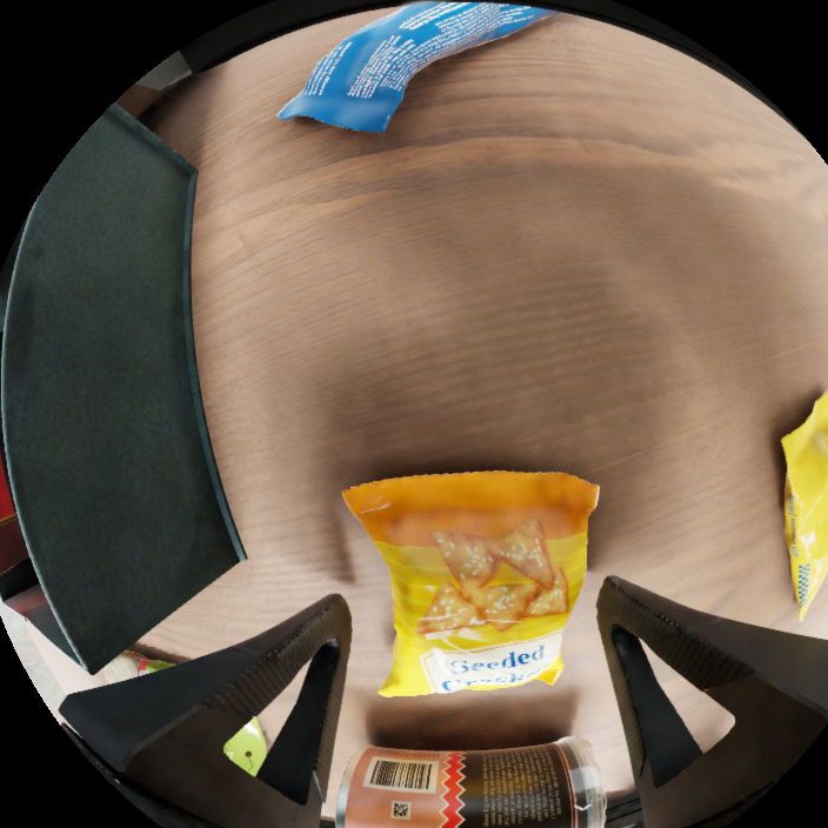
Relative to the gripper, the blue wrapped snack bar is on the left.
Pointing the fingers straight at the spot at (240, 367) calls for a shift of 8 cm left and 7 cm up.
From the wrist cam's viewpoint, getting the tool on the blue wrapped snack bar means going up.
